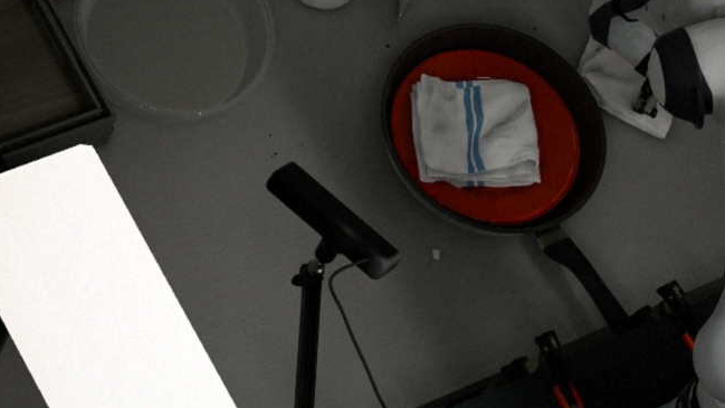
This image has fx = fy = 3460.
(1) How far from the surface at (x=696, y=198) is the white blue striped towel at pixel (x=497, y=113)? (Unit: feet) Leave out the unit.
Solution: 1.0
(2) How far from the surface at (x=512, y=149) is the surface at (x=541, y=219)? (Unit: feet) Leave out the unit.
Solution: 0.3
(3) How far from the surface at (x=449, y=81) is the surface at (x=332, y=73)? (Unit: feet) Leave out the unit.
Solution: 0.5
(4) How far from the surface at (x=465, y=39) is the surface at (x=32, y=127)? (Unit: feet) Leave out the unit.
Solution: 2.1
(5) Where along the depth axis is the white blue striped towel at pixel (x=497, y=113), counting from the camera? (Unit: feet) Leave out the unit.
Solution: 15.0
(6) Given 40 feet, is the surface at (x=512, y=149) nearer the camera than that? (yes/no)
Solution: yes
(7) camera to the surface at (x=541, y=219) distance pls
(Unit: feet) Leave out the unit.
Solution: 14.9
